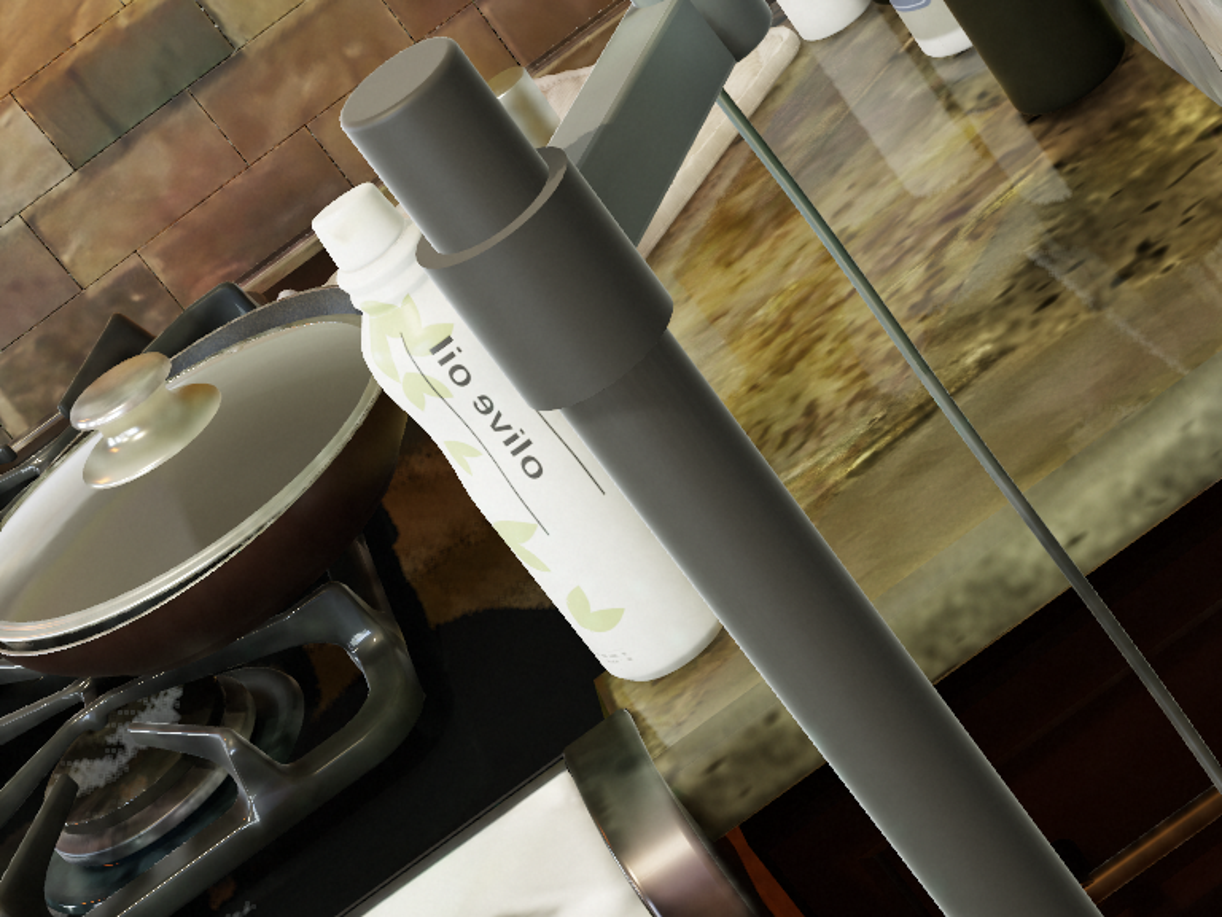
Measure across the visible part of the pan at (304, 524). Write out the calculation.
Physical span ~ 14.6 cm
Edge pixels: (67, 676), (399, 453)
Apparent span = sqrt((399 - 67)**2 + (676 - 453)**2) = 400 px
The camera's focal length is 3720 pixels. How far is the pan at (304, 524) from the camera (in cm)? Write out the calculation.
Depth = focal length * physical span / apparent span = 3720 * 14.6 / 400 = 135.8 cm
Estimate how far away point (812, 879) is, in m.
1.286
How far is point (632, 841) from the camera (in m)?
1.216
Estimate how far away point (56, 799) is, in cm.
135.7
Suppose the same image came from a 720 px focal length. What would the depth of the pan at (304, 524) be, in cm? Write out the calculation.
Depth = focal length * physical span / apparent span = 720 * 14.6 / 400 = 26.3 cm
